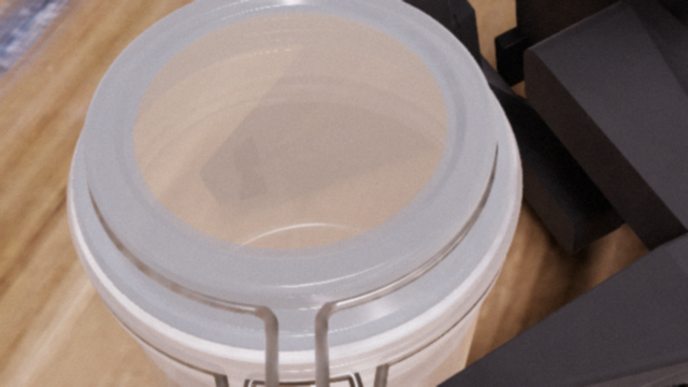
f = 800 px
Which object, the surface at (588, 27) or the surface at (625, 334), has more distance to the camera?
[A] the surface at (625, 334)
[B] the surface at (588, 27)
[B]
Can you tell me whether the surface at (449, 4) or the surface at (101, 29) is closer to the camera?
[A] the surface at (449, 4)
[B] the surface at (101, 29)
[A]
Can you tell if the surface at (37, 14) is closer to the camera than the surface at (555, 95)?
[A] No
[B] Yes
[A]
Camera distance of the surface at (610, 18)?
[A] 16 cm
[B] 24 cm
[A]
